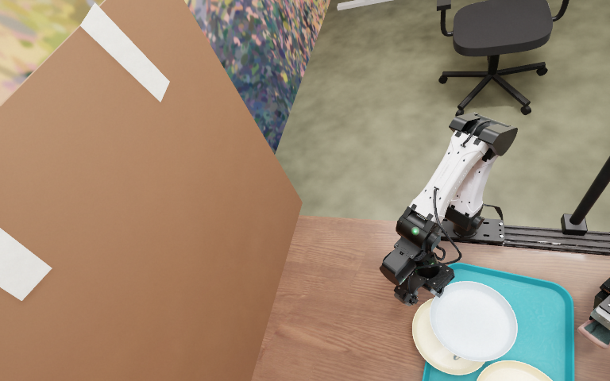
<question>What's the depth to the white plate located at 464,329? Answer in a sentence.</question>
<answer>The distance from the camera to the white plate located at 464,329 is 799 mm.</answer>
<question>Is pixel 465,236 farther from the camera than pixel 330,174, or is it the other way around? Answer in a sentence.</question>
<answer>Comparing pixel 465,236 with pixel 330,174, the object at greater depth is pixel 330,174.</answer>
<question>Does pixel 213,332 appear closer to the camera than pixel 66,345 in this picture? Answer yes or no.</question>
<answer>no</answer>
